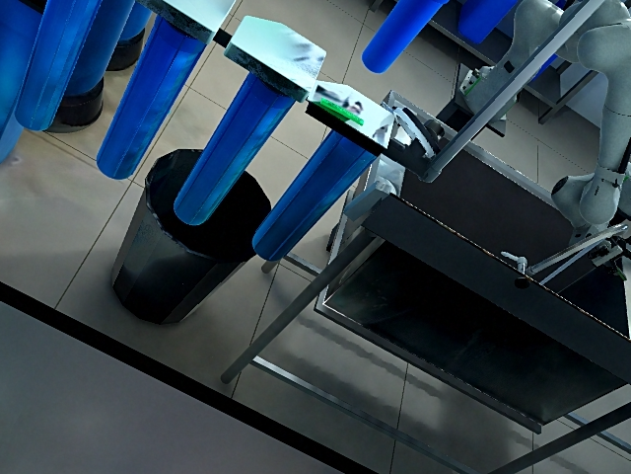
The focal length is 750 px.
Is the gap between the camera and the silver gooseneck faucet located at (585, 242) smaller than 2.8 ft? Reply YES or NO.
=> NO
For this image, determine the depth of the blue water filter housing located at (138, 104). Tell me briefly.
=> 5.6 ft.
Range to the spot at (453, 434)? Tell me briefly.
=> Close to 9.3 ft.
